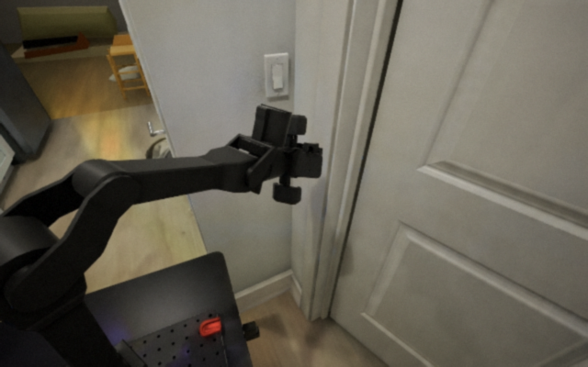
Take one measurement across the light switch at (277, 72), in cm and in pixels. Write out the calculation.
Real span ≈ 5.8 cm
Opposite edges: (277, 65), (277, 87)
Span in pixels = 87 - 65 = 22 px
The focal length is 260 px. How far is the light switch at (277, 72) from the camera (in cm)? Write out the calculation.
Distance = focal length * real span / span in pixels = 260 * 5.8 / 22 = 68.5 cm
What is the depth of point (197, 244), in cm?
168.3
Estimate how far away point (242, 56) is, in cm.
65.1
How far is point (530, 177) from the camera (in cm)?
48.7
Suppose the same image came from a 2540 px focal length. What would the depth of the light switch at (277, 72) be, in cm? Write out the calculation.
Distance = focal length * real span / span in pixels = 2540 * 5.8 / 22 = 669.6 cm
